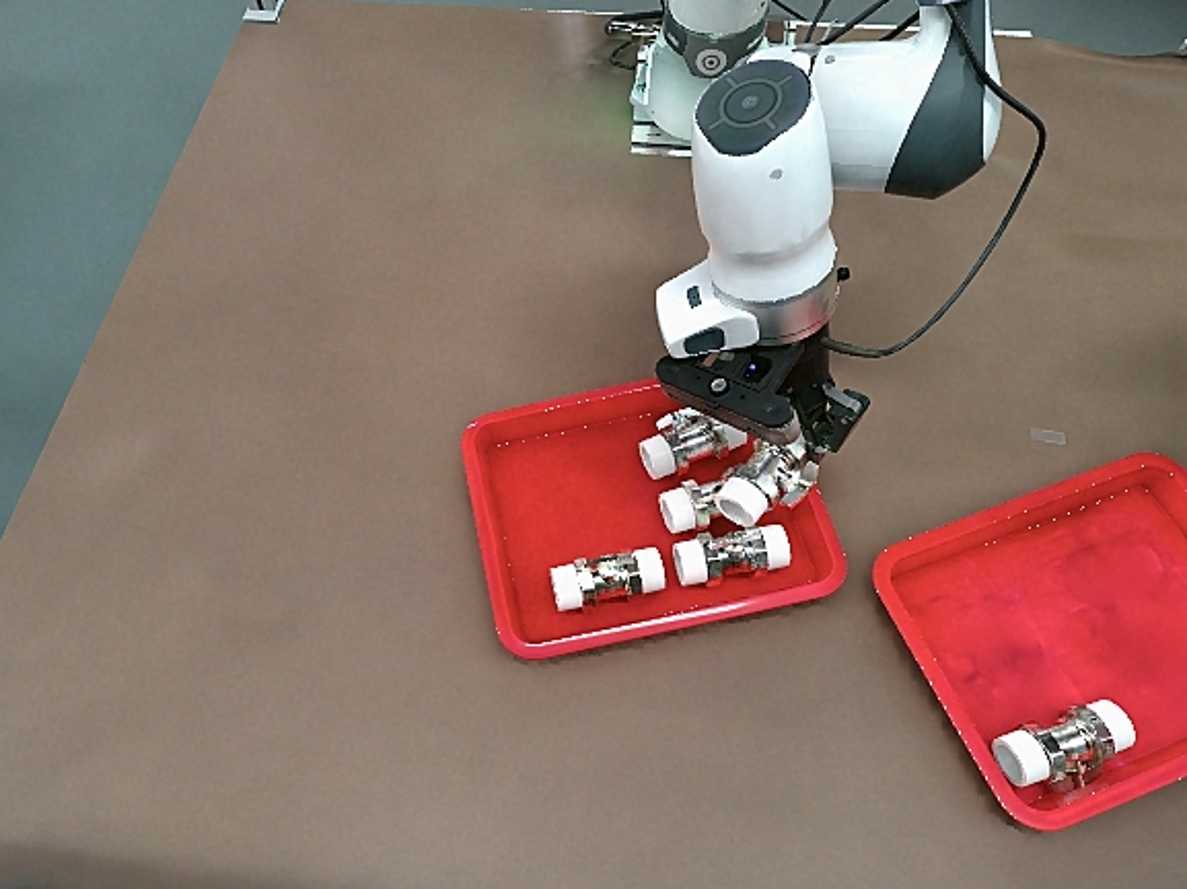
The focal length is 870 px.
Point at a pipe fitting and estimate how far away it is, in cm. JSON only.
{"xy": [768, 466], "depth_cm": 76.1}
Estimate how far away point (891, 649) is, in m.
0.810
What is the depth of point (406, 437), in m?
0.948
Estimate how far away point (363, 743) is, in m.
0.799
